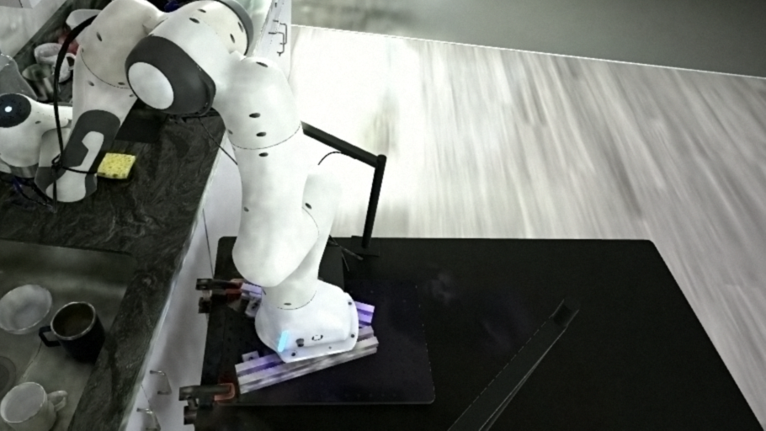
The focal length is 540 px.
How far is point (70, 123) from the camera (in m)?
0.963
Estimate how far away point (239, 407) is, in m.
1.097
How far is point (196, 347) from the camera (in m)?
1.518
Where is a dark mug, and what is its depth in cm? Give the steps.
Location: (75, 331)
Edges: (58, 309), (89, 357)
Span in pixels = √((89 − 58)² + (357 − 309)²) = 57 px
Real span ≈ 12.5 cm
Distance from the camera = focal length × real span ÷ span in pixels = 540 × 12.5 ÷ 57 = 118.4 cm
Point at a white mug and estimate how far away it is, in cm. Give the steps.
Location: (31, 400)
Edges: (1, 400), (56, 415)
Span in pixels = √((56 − 1)² + (415 − 400)²) = 57 px
Real span ≈ 10.7 cm
Distance from the camera = focal length × real span ÷ span in pixels = 540 × 10.7 ÷ 57 = 101.4 cm
